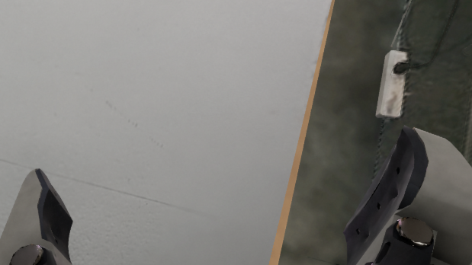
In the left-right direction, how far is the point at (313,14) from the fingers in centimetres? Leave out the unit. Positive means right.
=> 11.5
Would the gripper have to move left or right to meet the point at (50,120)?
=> left
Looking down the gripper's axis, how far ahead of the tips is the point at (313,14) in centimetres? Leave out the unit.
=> 23.6
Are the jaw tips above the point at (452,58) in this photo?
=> no
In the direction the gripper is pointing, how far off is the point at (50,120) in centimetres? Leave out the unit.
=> 15.4
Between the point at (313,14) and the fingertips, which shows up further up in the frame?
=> the point at (313,14)
